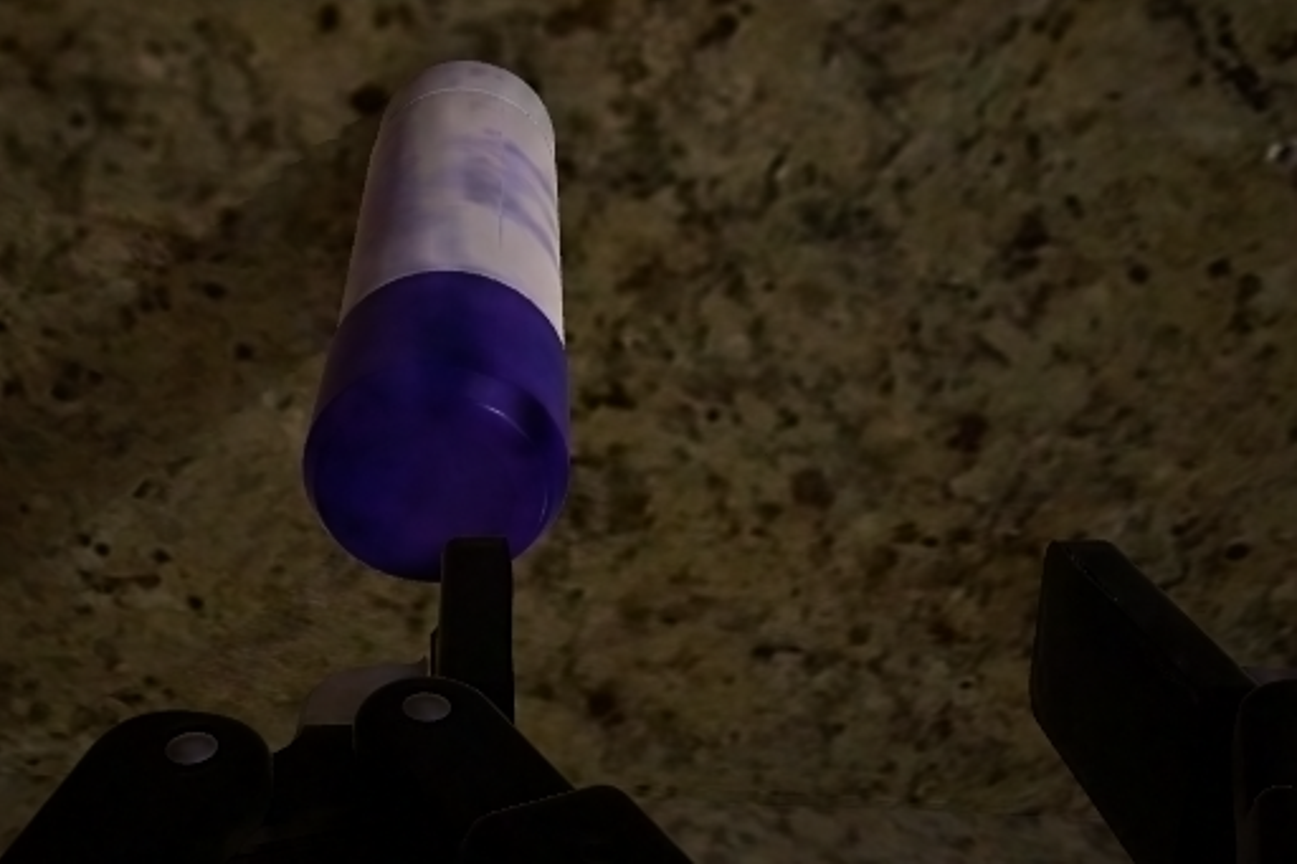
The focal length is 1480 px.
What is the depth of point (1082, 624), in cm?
15.1
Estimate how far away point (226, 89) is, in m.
0.29
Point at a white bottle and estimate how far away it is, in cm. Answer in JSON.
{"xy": [490, 214], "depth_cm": 23.0}
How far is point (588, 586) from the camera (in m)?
0.36
